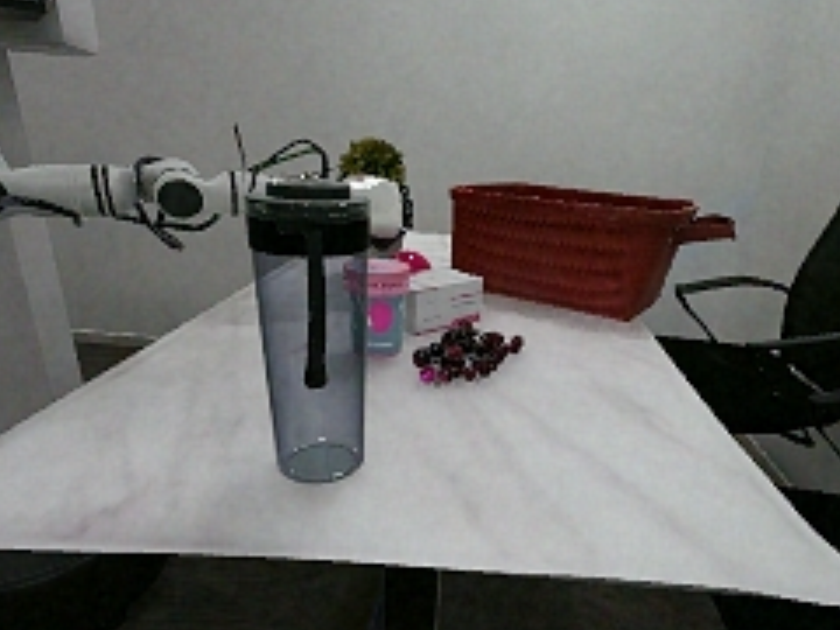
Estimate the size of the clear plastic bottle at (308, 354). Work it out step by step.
True span ≈ 21.0 cm
Edge pixels: (308, 179), (308, 482)
Span in the image = 482 − 179 = 303 px
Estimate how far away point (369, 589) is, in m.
1.252
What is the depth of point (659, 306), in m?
2.242
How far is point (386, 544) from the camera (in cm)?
35.2
